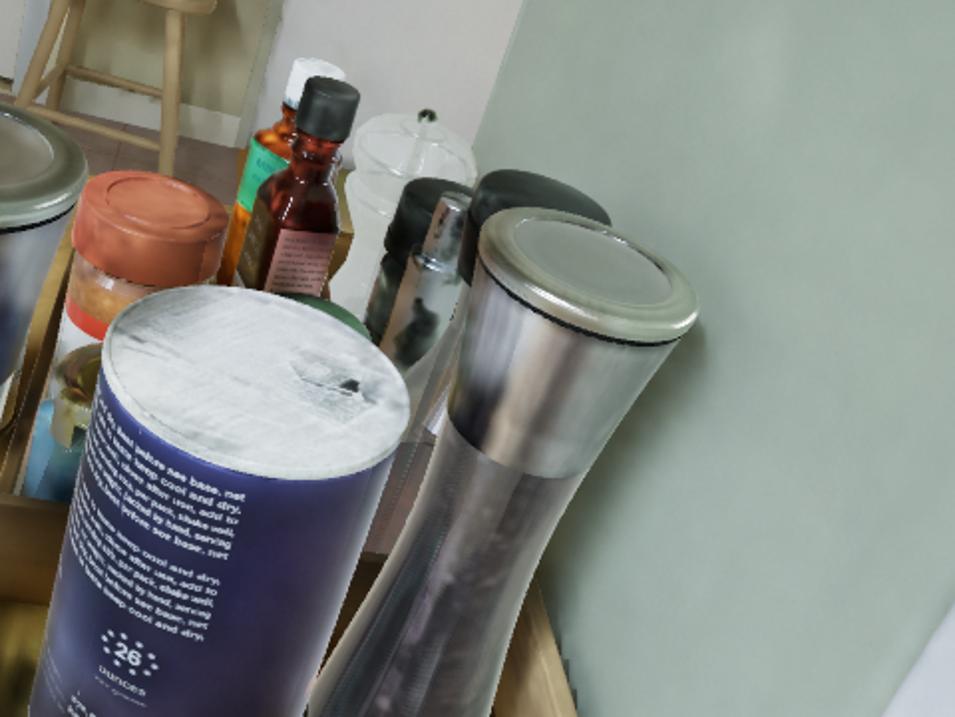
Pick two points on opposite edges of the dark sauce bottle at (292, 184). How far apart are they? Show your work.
Physical size ≈ 3.5 cm
Opposite edges: (266, 177), (336, 196)
Size in pixels = sqrt((336 - 266)^2 + (196 - 177)^2) = 73 px
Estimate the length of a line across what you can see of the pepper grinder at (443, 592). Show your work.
Physical size ≈ 4.5 cm
Opposite edges: (384, 566), (514, 623)
Size in pixels = sqrt((514 - 384)^2 + (623 - 566)^2) = 142 px
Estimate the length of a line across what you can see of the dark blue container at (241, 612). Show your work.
Physical size ≈ 8.0 cm
Opposite edges: (73, 490), (361, 549)
Size in pixels = sqrt((361 - 73)^2 + (549 - 490)^2) = 294 px
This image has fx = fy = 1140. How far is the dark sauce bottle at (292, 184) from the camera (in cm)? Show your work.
Distance from the camera = focal length * physical size / size in pixels = 1140 * 3.5 / 73 = 54.7 cm
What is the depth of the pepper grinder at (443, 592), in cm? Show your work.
Distance from the camera = focal length * physical size / size in pixels = 1140 * 4.5 / 142 = 36.1 cm
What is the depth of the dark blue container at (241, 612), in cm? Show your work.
Distance from the camera = focal length * physical size / size in pixels = 1140 * 8.0 / 294 = 31.0 cm
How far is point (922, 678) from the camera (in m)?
0.229
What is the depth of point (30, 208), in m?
0.251
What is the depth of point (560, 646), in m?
0.406
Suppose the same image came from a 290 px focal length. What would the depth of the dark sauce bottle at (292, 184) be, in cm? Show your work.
Distance from the camera = focal length * physical size / size in pixels = 290 * 3.5 / 73 = 13.9 cm
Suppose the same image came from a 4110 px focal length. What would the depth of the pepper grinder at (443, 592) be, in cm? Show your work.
Distance from the camera = focal length * physical size / size in pixels = 4110 * 4.5 / 142 = 130.2 cm
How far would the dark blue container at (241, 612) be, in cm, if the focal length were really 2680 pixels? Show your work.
Distance from the camera = focal length * physical size / size in pixels = 2680 * 8.0 / 294 = 72.9 cm
